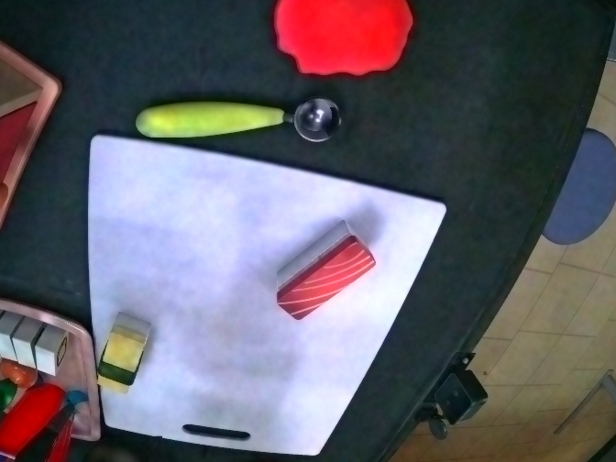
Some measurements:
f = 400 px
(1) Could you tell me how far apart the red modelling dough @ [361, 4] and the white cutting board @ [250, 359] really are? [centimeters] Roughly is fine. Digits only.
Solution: 31
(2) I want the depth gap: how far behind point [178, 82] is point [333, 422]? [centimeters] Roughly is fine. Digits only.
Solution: 18
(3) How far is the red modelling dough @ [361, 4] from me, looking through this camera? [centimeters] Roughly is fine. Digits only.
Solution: 22
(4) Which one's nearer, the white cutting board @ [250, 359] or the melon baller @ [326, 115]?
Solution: melon baller
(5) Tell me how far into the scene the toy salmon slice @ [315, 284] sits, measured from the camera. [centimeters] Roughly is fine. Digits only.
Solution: 28
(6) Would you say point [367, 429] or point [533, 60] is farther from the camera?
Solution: point [367, 429]
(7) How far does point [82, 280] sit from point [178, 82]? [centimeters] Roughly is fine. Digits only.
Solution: 19
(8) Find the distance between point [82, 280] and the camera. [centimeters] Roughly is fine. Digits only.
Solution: 31
